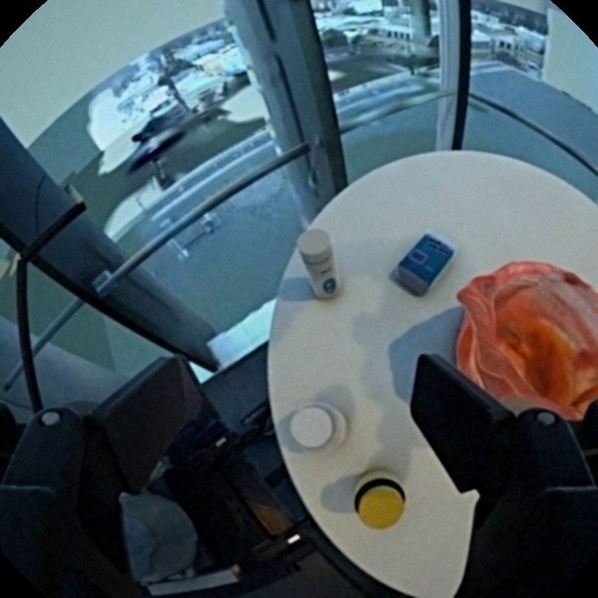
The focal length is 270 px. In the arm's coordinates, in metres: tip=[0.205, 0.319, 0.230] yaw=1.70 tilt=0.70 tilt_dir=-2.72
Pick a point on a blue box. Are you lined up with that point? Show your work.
Blue box: pixel (433, 258)
Where the gripper would land, going straight down: (349, 419)
Offset right in the picture ~ 0.145 m
Offset up in the picture ~ 0.208 m
Picture right, in the arm's axes = (cos(yaw), sin(yaw)) = (cos(1.70), sin(1.70)) = (-0.129, 0.992)
Picture up, in the arm's axes = (-sin(yaw), cos(yaw)) = (-0.992, -0.129)
Move = offset right * picture right + offset up * picture up = 0.145 * (-0.129, 0.992) + 0.208 * (-0.992, -0.129) = (-0.225, 0.117) m
New position = tip + move = (0.205, 0.319) + (-0.225, 0.117) = (-0.020, 0.436) m
Distance to move = sqrt((-0.225)**2 + 0.117**2) = 0.254 m
Lined up (within 0.02 m)? 0.254 >= 0.02, so no
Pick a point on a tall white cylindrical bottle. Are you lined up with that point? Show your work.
Tall white cylindrical bottle: pixel (321, 270)
Where the gripper would land, going straight down: (349, 419)
Offset right in the picture ~ -0.018 m
Offset up in the picture ~ 0.178 m
Picture right, in the arm's axes = (cos(yaw), sin(yaw)) = (cos(1.70), sin(1.70)) = (-0.129, 0.992)
Picture up, in the arm's axes = (-sin(yaw), cos(yaw)) = (-0.992, -0.129)
Move = offset right * picture right + offset up * picture up = -0.018 * (-0.129, 0.992) + 0.178 * (-0.992, -0.129) = (-0.174, -0.041) m
New position = tip + move = (0.205, 0.319) + (-0.174, -0.041) = (0.031, 0.278) m
Distance to move = sqrt((-0.174)**2 + (-0.041)**2) = 0.179 m
Lined up (within 0.02 m)? 0.179 >= 0.02, so no
